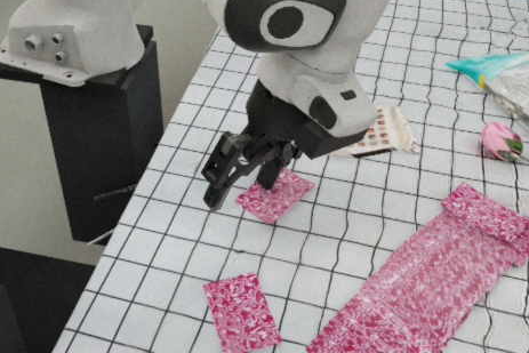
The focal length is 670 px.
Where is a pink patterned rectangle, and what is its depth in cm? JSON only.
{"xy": [288, 185], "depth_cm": 82.0}
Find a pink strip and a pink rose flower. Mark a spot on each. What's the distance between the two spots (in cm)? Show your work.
Pink strip: at (415, 320), depth ≈ 66.2 cm
Pink rose flower: at (504, 151), depth ≈ 84.1 cm
Gap in the image plane ≈ 22.2 cm
Depth gap = 84.1 - 66.2 = 17.9 cm
Straight-line distance = sqrt(gap in the image plane^2 + depth gap^2) = sqrt(22.2^2 + 17.9^2) = 28.5 cm
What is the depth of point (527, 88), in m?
0.927
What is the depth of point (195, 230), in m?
0.763
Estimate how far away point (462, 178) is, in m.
0.832
